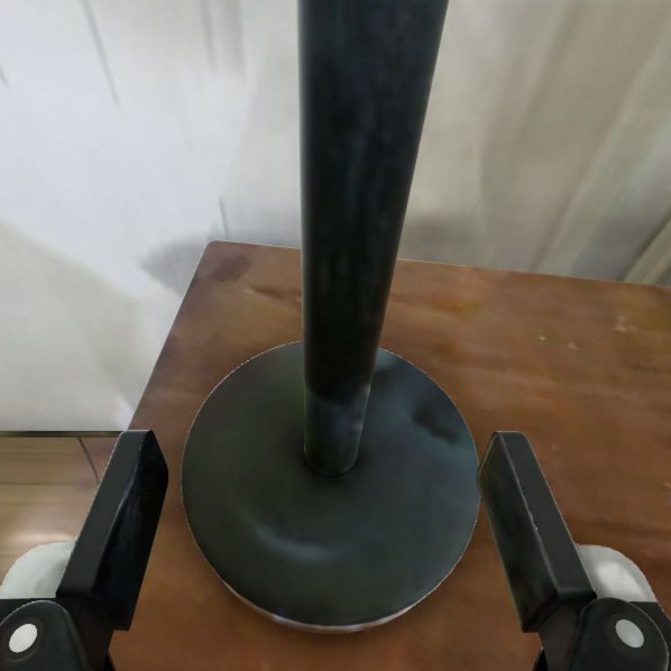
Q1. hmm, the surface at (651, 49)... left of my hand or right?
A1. right

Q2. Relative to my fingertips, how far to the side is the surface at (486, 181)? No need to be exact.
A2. right 0.16m

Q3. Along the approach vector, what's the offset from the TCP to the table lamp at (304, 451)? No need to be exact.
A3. around 0.05m

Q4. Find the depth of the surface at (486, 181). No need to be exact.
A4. around 0.42m

